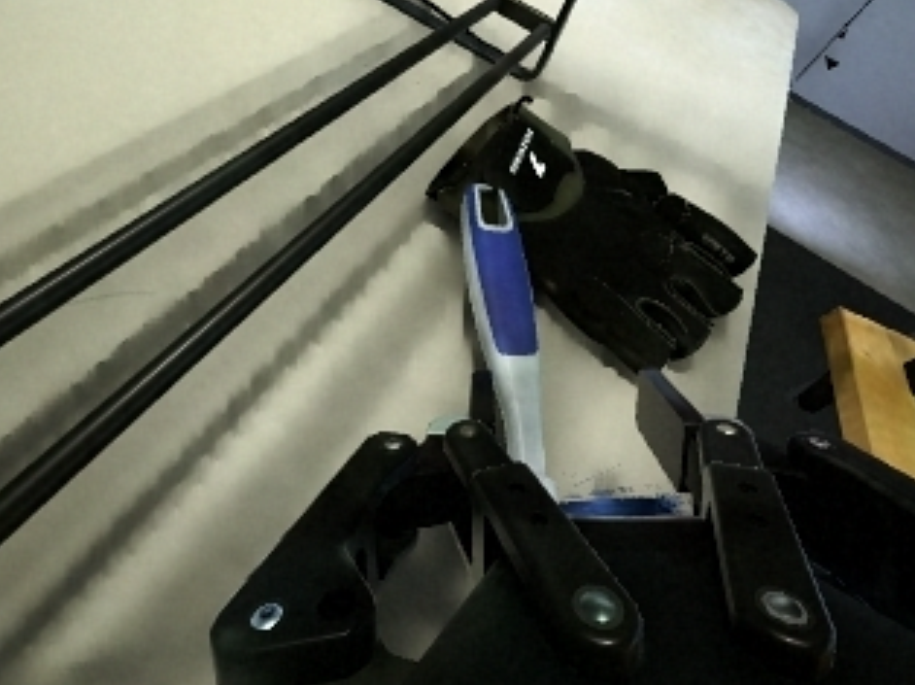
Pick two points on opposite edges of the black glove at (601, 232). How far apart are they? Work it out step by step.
Real size ≈ 17.0 cm
Opposite edges: (481, 125), (710, 328)
Apparent size = sqrt((710 - 481)^2 + (328 - 125)^2) = 306 px
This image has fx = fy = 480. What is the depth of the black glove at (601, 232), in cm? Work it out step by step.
Distance from the camera = focal length * real size / apparent size = 480 * 17.0 / 306 = 26.7 cm
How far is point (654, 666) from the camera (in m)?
0.065
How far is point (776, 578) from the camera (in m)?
0.072
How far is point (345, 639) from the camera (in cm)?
6.9
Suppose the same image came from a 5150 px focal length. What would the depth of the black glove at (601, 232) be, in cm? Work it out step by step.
Distance from the camera = focal length * real size / apparent size = 5150 * 17.0 / 306 = 286.1 cm
